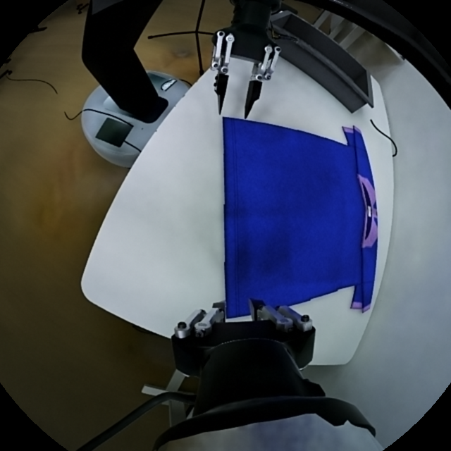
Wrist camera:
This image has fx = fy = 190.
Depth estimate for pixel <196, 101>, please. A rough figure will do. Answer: 28 cm
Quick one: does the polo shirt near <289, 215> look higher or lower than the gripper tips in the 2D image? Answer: higher
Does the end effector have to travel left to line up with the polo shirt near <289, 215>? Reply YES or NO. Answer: NO
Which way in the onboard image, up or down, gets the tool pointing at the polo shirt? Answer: up
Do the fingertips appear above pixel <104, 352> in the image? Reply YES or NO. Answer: YES
